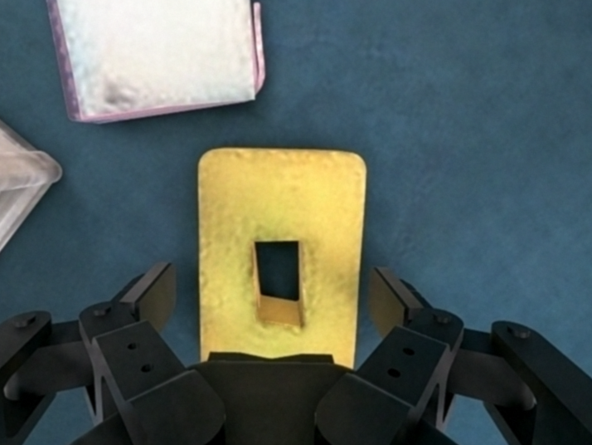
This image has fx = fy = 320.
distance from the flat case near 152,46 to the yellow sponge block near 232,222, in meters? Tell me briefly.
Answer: About 0.078 meters apart.
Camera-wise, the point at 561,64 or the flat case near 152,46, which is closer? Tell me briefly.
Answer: Looks like the flat case near 152,46.
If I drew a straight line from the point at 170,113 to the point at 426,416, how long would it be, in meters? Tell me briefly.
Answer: I get 0.146 meters.
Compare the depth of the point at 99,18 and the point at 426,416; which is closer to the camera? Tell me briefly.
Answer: The point at 426,416 sits closer.
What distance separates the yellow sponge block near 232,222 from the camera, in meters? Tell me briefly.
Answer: Roughly 0.134 meters from the viewpoint.
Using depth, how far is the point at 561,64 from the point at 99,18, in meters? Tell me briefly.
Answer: Around 0.206 meters, point to point.
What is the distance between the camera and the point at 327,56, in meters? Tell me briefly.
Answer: Approximately 0.142 meters.
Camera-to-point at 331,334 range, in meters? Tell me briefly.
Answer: It's about 0.151 meters away.
